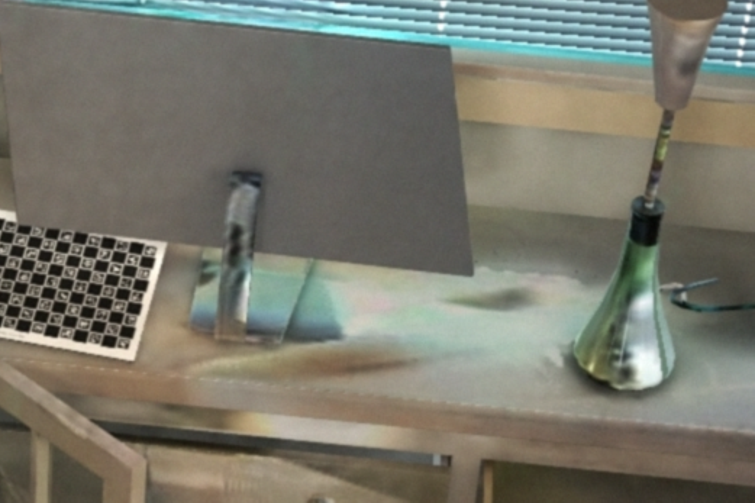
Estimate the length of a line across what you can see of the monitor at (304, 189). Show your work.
Actual size ~ 61.9 cm
Endpoints: (10, 159), (467, 206)
Size in pixels = sqrt((467 - 10)**2 + (206 - 159)**2) = 459 px
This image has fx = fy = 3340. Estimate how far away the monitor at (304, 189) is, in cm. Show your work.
Depth = focal length * actual size / size in pixels = 3340 * 61.9 / 459 = 450.4 cm
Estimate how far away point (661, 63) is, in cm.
423.6
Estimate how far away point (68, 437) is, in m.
4.221
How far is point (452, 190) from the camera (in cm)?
446.1
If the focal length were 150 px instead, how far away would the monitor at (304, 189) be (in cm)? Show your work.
Depth = focal length * actual size / size in pixels = 150 * 61.9 / 459 = 20.2 cm
